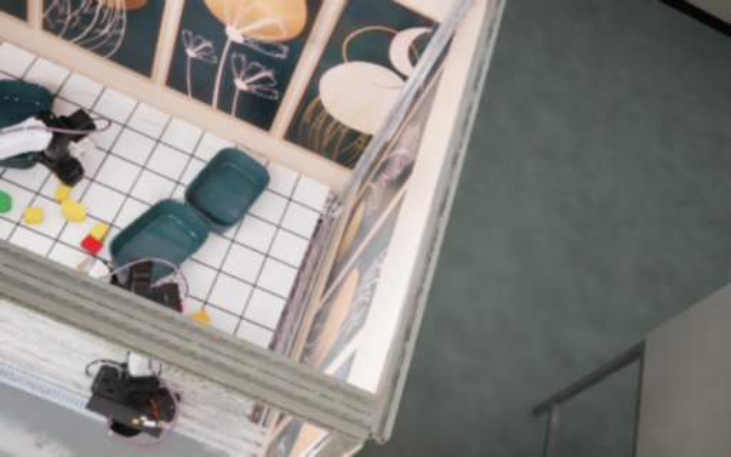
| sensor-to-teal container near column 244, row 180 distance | 2.34 metres |
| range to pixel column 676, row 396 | 2.33 metres |
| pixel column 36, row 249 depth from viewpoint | 2.05 metres |
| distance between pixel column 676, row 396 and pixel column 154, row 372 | 1.44 metres |
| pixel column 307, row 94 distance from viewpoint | 2.16 metres |
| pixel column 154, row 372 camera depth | 1.81 metres |
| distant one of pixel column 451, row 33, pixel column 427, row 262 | pixel column 451, row 33 |
